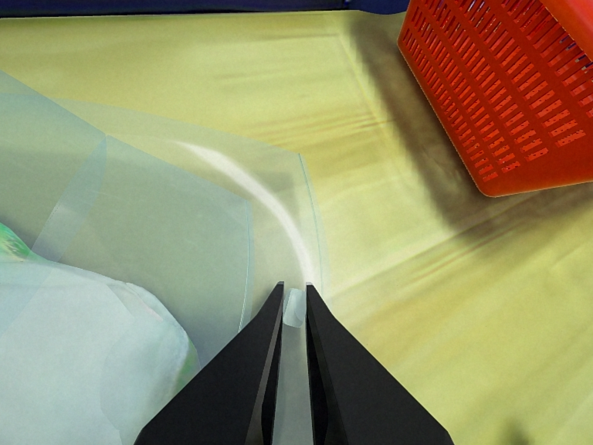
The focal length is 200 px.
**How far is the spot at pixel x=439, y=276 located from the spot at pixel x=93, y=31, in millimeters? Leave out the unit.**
331

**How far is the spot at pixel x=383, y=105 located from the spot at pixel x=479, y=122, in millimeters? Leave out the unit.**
107

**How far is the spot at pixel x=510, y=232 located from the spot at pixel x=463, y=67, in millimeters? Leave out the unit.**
147

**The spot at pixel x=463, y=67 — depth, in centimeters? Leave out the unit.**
16.2

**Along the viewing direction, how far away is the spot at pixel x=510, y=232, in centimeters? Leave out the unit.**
18.1

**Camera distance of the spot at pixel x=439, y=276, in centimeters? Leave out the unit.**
15.4

